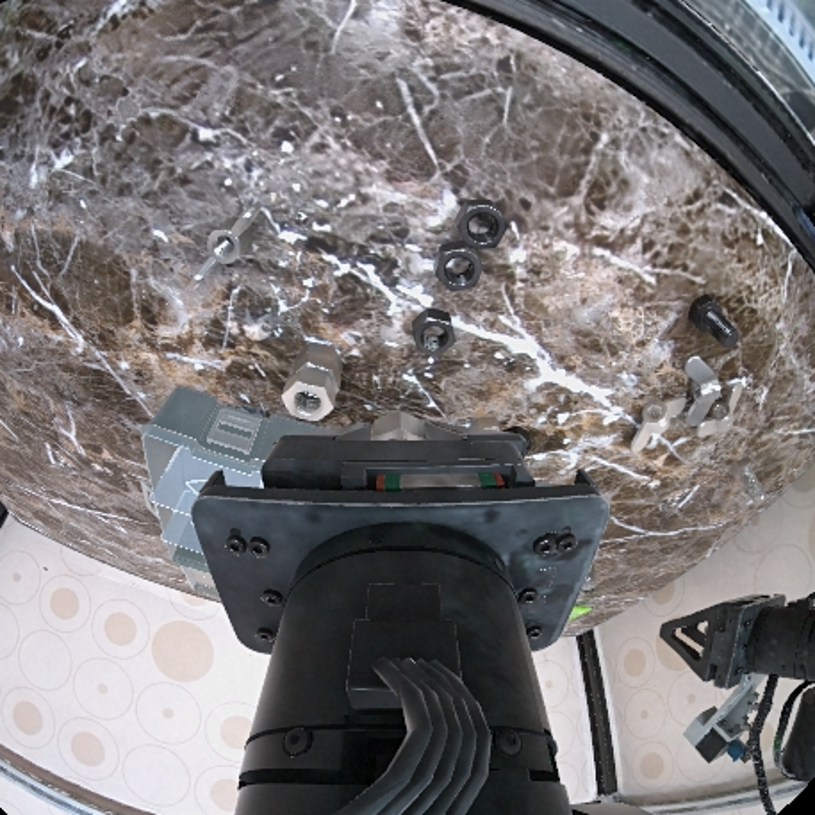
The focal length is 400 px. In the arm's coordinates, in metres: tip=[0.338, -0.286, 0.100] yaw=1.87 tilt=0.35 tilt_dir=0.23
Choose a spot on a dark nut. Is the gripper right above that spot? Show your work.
Dark nut: at (434, 343)
Going straight down, the gripper lands at: (399, 371)
Offset right in the image ≈ 0.018 m
Offset up in the image ≈ 0.025 m
Image right, in the arm's axes = (cos(yaw), sin(yaw)) = (cos(1.87), sin(1.87)) = (-0.295, 0.956)
Image up, in the arm's axes = (-sin(yaw), cos(yaw)) = (-0.956, -0.295)
Move = offset right × image right + offset up × image up = 0.018 × (-0.295, 0.956) + 0.025 × (-0.956, -0.295) = (-0.029, 0.010) m
Goal = tip + move = (0.338, -0.286) + (-0.029, 0.010) = (0.309, -0.276) m
Length of the move = √((-0.029)² + 0.010²) = 0.031 m
Lined up (within 0.02 m)? 0.031 ≥ 0.02, so no
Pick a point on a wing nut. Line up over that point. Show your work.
Wing nut: at (230, 229)
Going straight down, the gripper lands at: (399, 371)
Offset right in the image ≈ -0.076 m
Offset up in the image ≈ 0.092 m
Image right, in the arm's axes = (cos(yaw), sin(yaw)) = (cos(1.87), sin(1.87)) = (-0.295, 0.956)
Image up, in the arm's axes = (-sin(yaw), cos(yaw)) = (-0.956, -0.295)
Move = offset right × image right + offset up × image up = -0.076 × (-0.295, 0.956) + 0.092 × (-0.956, -0.295) = (-0.066, -0.100) m
Goal = tip + move = (0.338, -0.286) + (-0.066, -0.100) = (0.272, -0.386) m
Length of the move = √((-0.066)² + (-0.100)²) = 0.120 m
Lined up already (within 0.02 m)? 0.120 ≥ 0.02, so no
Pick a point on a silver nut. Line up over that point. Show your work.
Silver nut: at (300, 403)
Going straight down, the gripper lands at: (399, 371)
Offset right in the image ≈ -0.051 m
Offset up in the image ≈ 0.002 m
Image right, in the arm's axes = (cos(yaw), sin(yaw)) = (cos(1.87), sin(1.87)) = (-0.295, 0.956)
Image up, in the arm's axes = (-sin(yaw), cos(yaw)) = (-0.956, -0.295)
Move = offset right × image right + offset up × image up = -0.051 × (-0.295, 0.956) + 0.002 × (-0.956, -0.295) = (0.013, -0.049) m
Goal = tip + move = (0.338, -0.286) + (0.013, -0.049) = (0.351, -0.335) m
Length of the move = √(0.013² + (-0.049)²) = 0.051 m
Lined up already (within 0.02 m)? 0.051 ≥ 0.02, so no
